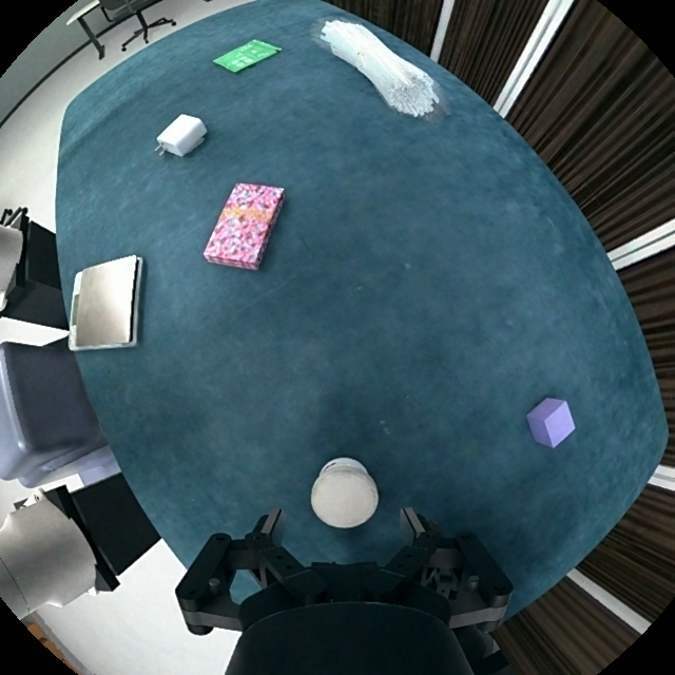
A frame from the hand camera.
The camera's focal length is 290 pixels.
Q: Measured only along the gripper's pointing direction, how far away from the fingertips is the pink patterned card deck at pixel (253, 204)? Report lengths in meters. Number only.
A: 0.071
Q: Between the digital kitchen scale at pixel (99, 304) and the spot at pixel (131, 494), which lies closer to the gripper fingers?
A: digital kitchen scale
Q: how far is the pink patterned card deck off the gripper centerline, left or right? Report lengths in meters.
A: 0.092 left
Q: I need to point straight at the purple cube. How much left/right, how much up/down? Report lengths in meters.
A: 0.211 right, 0.040 up
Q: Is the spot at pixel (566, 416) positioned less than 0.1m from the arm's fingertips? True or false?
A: False
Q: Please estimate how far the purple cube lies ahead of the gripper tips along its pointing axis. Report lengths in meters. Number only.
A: 0.053
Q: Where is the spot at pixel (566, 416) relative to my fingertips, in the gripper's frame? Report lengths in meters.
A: 0.236 right, 0.050 up, 0.053 forward
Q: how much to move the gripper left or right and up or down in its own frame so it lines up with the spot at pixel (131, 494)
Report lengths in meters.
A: 0.363 left, 0.123 down
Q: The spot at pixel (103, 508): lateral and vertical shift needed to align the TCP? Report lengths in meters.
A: 0.363 left, 0.123 down
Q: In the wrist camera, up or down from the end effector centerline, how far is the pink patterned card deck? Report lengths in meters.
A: 0.277 up
